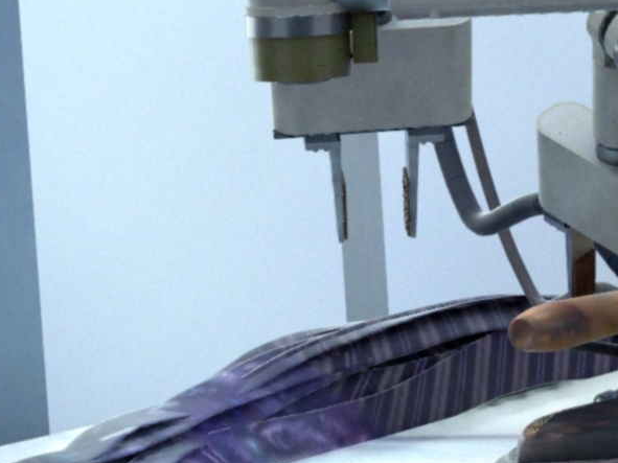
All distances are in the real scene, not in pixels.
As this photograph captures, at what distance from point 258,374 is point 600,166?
0.400m

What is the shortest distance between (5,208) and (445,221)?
1.616 metres

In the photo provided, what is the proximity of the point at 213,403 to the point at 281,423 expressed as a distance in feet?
0.259

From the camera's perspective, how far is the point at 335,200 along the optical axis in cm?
325.7

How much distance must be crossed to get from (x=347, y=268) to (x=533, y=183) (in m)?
1.034

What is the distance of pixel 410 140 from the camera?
323.4cm

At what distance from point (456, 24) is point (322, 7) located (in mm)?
441

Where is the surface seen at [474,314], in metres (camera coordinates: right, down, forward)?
(0.148, 0.074, 3.873)

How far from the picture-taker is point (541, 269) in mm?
5283

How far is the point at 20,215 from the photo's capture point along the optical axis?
151.23 inches

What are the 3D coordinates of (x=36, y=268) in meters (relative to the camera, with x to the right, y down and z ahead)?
(-0.244, 0.033, 3.859)

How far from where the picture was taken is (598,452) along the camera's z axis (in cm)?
341.3

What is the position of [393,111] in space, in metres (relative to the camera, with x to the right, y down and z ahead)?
(0.063, -0.090, 3.218)

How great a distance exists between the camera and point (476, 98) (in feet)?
17.457

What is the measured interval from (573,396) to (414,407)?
0.185 meters

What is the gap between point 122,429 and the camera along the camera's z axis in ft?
11.318

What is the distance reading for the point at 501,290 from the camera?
5.332 m

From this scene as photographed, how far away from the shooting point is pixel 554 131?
3400 millimetres
